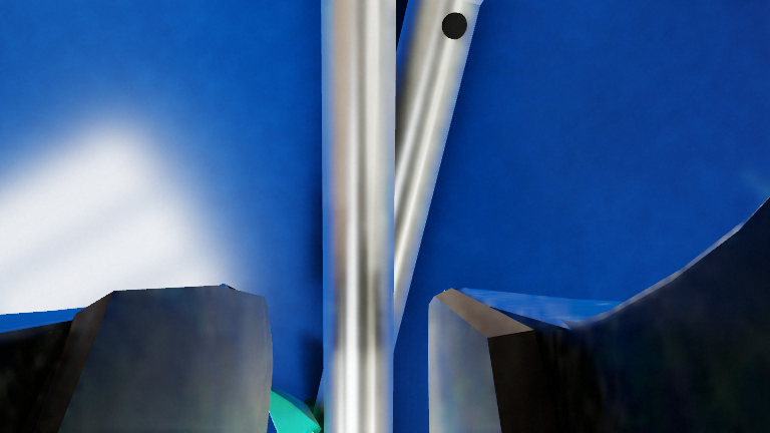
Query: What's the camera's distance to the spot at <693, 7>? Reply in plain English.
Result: Around 11.3 cm.
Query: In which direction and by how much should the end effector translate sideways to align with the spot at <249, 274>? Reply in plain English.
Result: Estimate: 1.4 cm to the left.
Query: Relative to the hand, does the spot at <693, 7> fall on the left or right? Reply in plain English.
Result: Right!
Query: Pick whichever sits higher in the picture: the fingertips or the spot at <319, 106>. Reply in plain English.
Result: In the picture, the spot at <319, 106> appears higher than the fingertips.
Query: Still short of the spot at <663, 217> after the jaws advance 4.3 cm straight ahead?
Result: no
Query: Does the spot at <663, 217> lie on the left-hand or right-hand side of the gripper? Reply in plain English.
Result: That's right.
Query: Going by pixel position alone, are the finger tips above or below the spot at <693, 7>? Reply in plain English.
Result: In the image, the finger tips are below the spot at <693, 7>.
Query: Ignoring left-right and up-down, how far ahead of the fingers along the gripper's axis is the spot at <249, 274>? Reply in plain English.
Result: 1.9 cm ahead.
